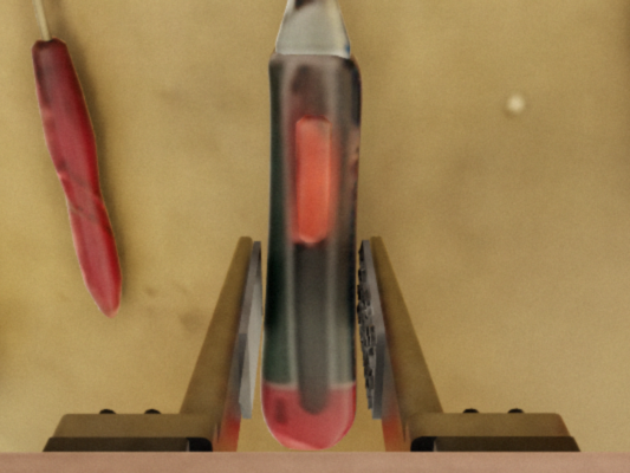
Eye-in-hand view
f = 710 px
Operator: Compute the norm of the vector from the small red screwdriver at (67, 133) to the spot at (323, 304).
Robot: roughly 100 millimeters
Operator: Could you work out the distance between the spot at (122, 434) and the spot at (93, 190)?
Robot: roughly 138 millimeters
Operator: Tell me how far into the scene the small red screwdriver at (67, 133) sits, measured from the camera.
Robot: roughly 224 millimeters
